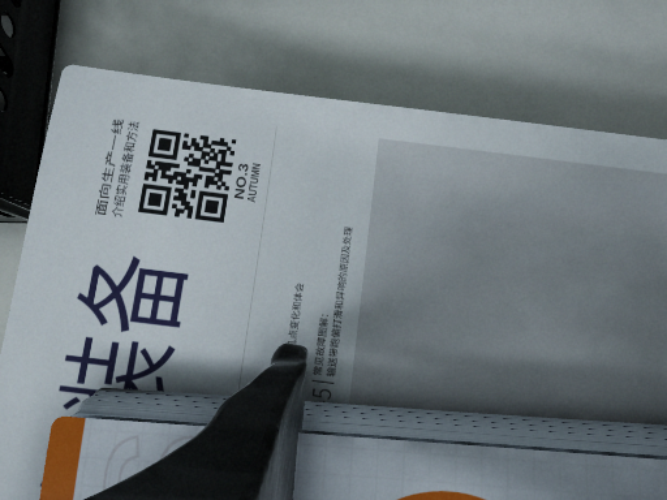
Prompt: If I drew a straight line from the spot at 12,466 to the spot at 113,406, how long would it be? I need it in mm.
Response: about 29 millimetres

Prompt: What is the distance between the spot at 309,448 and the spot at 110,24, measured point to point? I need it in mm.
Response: about 181 millimetres

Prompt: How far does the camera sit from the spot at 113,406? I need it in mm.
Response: about 118 millimetres

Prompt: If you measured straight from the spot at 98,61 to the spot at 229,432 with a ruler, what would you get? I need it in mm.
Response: about 178 millimetres

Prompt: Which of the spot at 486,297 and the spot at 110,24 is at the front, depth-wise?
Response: the spot at 486,297

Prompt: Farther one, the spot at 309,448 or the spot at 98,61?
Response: the spot at 98,61

